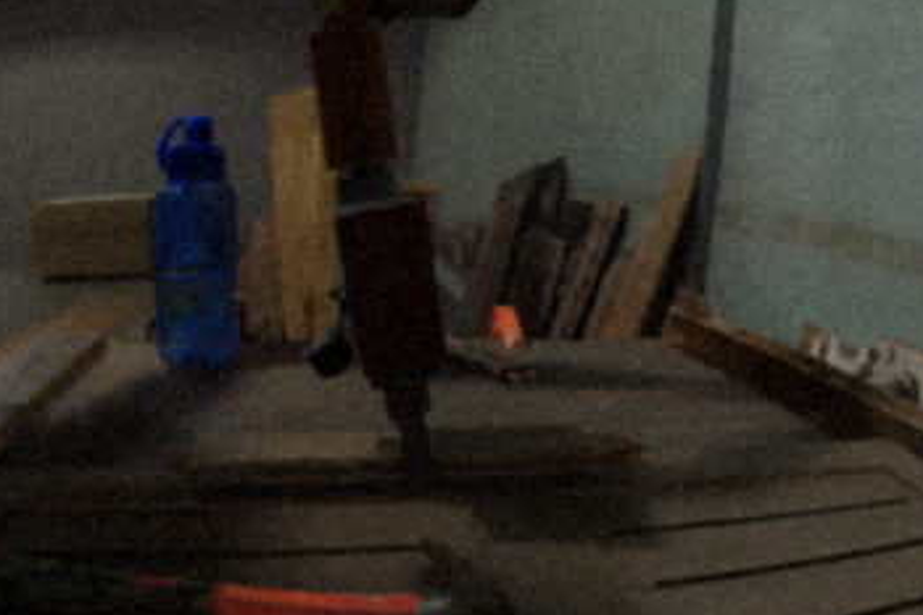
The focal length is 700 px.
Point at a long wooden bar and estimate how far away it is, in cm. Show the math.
Pixel: (344, 452)
Edges: (169, 460), (643, 448)
Apparent size = √((643 − 169)² + (460 − 448)²) = 474 px
True size ≈ 30.6 cm
Depth = focal length × true size / apparent size = 700 × 30.6 / 474 = 45.2 cm
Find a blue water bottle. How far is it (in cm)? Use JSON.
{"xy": [188, 217], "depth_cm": 62.8}
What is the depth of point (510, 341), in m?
0.86
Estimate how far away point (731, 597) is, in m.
0.35
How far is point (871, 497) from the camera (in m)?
0.48
